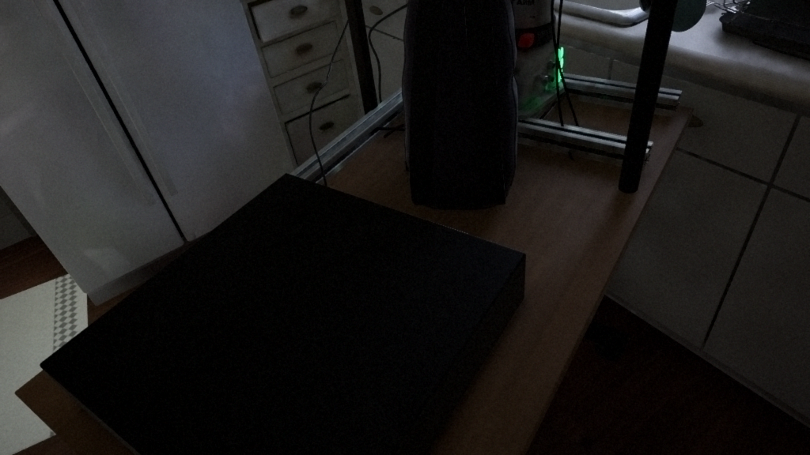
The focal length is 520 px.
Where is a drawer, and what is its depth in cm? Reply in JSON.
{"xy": [307, 48], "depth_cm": 212.6}
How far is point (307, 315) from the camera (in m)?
0.638
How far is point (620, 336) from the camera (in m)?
1.514
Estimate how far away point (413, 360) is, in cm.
57.0
